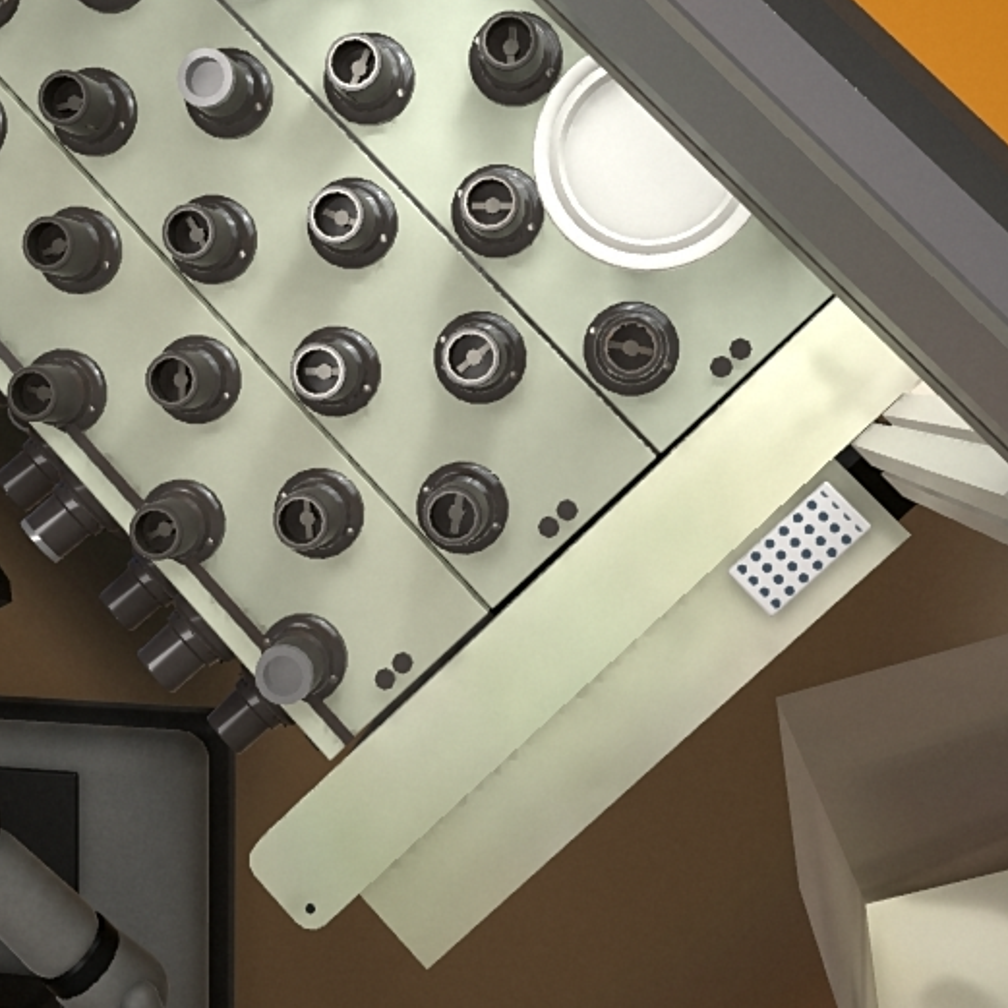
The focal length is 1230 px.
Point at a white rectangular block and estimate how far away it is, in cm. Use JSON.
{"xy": [782, 581], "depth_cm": 75.3}
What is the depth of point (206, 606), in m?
0.82
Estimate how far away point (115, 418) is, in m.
0.84
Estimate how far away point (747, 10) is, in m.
0.41
